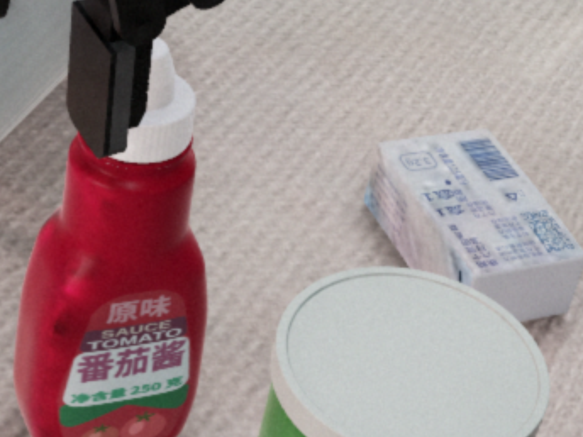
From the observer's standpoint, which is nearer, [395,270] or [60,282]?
[395,270]

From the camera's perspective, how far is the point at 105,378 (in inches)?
27.11

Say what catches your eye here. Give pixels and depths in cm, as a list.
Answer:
- red bottle (107, 385): 69.1 cm

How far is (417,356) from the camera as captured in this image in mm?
481

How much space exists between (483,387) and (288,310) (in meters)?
0.052

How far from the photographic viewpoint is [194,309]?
686mm

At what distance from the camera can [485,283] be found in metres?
0.792

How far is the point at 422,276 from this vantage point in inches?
19.82

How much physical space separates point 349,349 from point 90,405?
0.235 metres

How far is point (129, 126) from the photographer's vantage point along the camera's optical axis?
1.655ft

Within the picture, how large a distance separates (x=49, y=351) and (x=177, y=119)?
3.92 inches

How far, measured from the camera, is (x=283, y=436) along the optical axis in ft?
1.556

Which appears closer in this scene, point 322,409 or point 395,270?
point 322,409

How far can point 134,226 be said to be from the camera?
0.650 m

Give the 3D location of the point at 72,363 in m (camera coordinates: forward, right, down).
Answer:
(0.680, -0.075, 0.050)

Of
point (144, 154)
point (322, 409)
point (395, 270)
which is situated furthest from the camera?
point (144, 154)

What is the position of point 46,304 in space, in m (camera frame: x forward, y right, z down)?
(0.672, -0.083, 0.029)

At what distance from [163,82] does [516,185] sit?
0.250m
